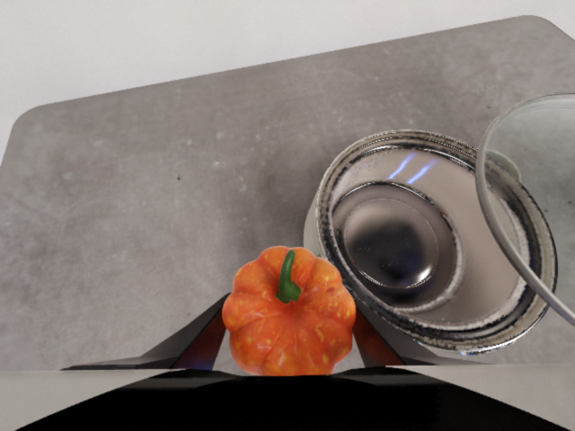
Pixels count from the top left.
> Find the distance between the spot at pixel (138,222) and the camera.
13.9 inches
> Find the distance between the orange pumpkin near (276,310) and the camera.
4.2 inches
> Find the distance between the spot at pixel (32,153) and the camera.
16.1 inches
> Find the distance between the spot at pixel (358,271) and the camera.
10.9 inches
